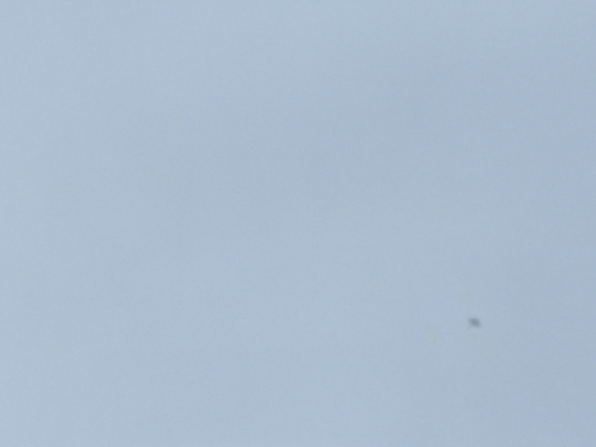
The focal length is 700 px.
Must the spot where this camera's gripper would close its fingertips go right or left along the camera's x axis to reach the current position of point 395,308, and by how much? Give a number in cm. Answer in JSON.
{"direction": "right", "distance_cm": 3.1}

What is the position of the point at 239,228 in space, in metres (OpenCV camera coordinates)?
(-0.018, 0.002, 0.213)

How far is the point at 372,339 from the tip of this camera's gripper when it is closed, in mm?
108

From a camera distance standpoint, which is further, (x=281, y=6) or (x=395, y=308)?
(x=281, y=6)

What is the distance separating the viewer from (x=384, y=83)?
9.02 inches

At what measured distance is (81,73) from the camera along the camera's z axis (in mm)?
260

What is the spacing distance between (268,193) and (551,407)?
100 millimetres

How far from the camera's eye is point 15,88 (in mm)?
263

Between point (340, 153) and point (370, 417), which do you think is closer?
point (370, 417)

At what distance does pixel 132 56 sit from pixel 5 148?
2.24 inches

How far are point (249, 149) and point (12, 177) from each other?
0.279 ft

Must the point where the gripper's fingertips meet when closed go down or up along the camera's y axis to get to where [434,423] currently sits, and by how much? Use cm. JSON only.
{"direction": "down", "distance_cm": 4.5}

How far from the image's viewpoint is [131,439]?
187 mm

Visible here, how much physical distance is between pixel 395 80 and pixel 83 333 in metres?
0.126

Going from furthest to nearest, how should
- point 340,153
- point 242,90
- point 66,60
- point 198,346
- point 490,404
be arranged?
point 66,60
point 242,90
point 340,153
point 198,346
point 490,404

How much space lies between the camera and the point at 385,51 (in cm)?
23.6

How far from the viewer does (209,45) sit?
0.254m

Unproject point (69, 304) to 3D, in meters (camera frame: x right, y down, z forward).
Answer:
(-0.070, 0.025, 0.212)

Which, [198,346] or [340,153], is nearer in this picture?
[198,346]

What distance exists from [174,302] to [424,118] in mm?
95

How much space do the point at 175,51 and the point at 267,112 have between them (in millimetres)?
49

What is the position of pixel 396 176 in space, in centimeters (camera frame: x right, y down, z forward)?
(2.9, -1.4, 21.1)

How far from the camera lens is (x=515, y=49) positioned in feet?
0.739

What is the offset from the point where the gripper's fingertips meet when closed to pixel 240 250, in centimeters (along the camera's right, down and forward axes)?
(-1.3, 0.4, 12.4)

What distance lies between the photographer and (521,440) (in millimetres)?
168

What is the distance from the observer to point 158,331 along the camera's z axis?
20.2 cm

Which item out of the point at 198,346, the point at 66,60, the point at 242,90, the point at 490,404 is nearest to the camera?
the point at 490,404
